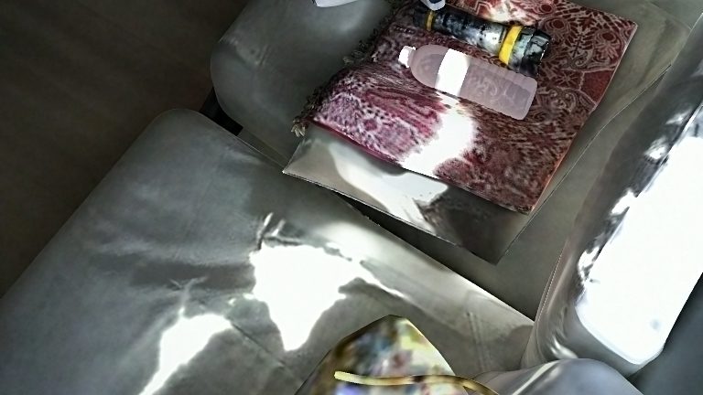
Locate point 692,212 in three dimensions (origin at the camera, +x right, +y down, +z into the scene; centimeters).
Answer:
(35.6, 1.6, 104.8)

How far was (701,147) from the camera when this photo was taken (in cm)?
107.9

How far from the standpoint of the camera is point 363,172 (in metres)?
1.356

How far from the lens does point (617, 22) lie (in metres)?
1.452

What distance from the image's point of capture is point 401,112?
1348 mm

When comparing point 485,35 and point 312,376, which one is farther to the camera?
point 485,35

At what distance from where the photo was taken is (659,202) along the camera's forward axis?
3.439 ft

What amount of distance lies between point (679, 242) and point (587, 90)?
435mm

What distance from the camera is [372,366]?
39.39 inches

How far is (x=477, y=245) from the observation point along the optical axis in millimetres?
1337

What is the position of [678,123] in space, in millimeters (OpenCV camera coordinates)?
(361, -81, 1107)

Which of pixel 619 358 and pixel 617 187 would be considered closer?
pixel 619 358

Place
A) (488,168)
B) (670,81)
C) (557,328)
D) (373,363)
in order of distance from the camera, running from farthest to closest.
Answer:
1. (488,168)
2. (670,81)
3. (557,328)
4. (373,363)

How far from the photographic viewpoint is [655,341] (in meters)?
0.998

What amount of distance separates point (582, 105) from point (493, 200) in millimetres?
214

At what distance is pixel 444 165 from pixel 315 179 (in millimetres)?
192

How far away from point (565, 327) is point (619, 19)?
58.9 cm
